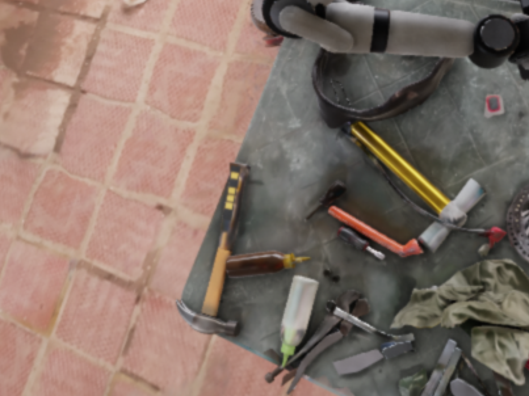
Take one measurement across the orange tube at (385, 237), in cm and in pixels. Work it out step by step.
Actual size ≈ 16.5 cm
Edges: (338, 219), (421, 252)
Apparent size = √((421 − 338)² + (252 − 219)²) = 89 px
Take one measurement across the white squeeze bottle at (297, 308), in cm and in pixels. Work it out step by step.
Actual size ≈ 12.5 cm
Edges: (288, 347), (306, 278)
Apparent size = √((306 − 288)² + (347 − 278)²) = 71 px
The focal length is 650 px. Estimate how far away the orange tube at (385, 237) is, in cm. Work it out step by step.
Distance from the camera = focal length × actual size ÷ apparent size = 650 × 16.5 ÷ 89 = 120.5 cm
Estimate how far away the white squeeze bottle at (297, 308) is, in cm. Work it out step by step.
Distance from the camera = focal length × actual size ÷ apparent size = 650 × 12.5 ÷ 71 = 114.4 cm
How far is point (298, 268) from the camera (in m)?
1.23
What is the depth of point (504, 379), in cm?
103.8
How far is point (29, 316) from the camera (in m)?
2.20
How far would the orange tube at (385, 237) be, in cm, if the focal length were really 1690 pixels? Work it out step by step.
Distance from the camera = focal length × actual size ÷ apparent size = 1690 × 16.5 ÷ 89 = 313.3 cm
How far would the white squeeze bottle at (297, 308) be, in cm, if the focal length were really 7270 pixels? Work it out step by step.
Distance from the camera = focal length × actual size ÷ apparent size = 7270 × 12.5 ÷ 71 = 1279.9 cm
